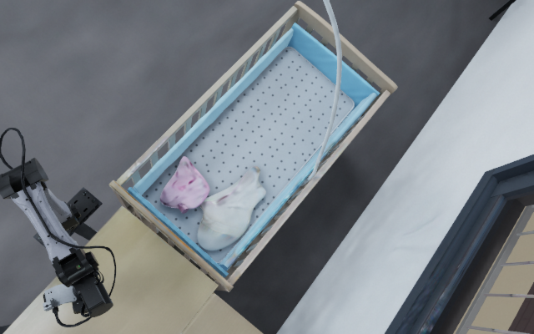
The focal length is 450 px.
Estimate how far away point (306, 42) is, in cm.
190.4
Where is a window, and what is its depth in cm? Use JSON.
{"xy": [406, 316], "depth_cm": 121.6}
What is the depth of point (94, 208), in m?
1.451
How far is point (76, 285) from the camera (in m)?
1.068
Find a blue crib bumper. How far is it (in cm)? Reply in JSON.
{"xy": [324, 60], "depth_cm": 191.4}
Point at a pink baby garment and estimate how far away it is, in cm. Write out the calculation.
Pixel: (187, 182)
Endpoints: (176, 207), (198, 171)
Apparent size = √((198 - 176)² + (207 - 171)²) = 42 px
True size ≈ 16.3 cm
Depth = focal length × true size / apparent size = 450 × 16.3 / 42 = 174.6 cm
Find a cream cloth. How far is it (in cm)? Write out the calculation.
Pixel: (232, 207)
Endpoints: (197, 236), (264, 189)
Apparent size = √((264 - 197)² + (236 - 189)²) = 82 px
True size ≈ 31.3 cm
Depth = focal length × true size / apparent size = 450 × 31.3 / 82 = 171.8 cm
